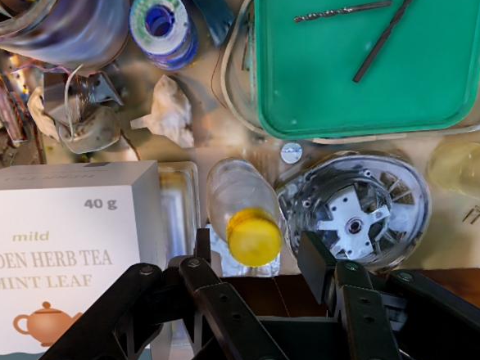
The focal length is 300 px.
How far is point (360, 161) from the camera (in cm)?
28.3
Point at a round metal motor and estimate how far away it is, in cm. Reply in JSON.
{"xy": [358, 226], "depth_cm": 27.1}
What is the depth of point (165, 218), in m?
0.23
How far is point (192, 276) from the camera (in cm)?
10.9
